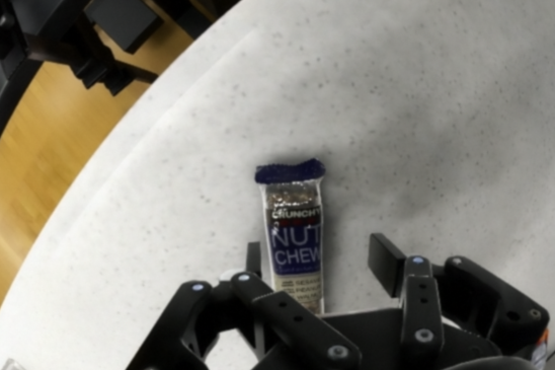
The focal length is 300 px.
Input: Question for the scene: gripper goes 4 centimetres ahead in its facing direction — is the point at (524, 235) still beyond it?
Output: no
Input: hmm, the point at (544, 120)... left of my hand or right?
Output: right
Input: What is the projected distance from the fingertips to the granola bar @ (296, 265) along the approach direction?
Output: roughly 0.9 centimetres
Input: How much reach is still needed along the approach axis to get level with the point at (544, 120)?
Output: roughly 2.2 centimetres
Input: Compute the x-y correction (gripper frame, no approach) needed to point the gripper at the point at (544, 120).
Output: 22.0 centimetres right, 9.7 centimetres up
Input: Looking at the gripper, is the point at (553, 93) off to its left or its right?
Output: right
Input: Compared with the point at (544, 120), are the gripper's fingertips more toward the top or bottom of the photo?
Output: bottom
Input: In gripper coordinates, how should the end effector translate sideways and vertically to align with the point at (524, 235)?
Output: 22.0 centimetres right, 1.1 centimetres down
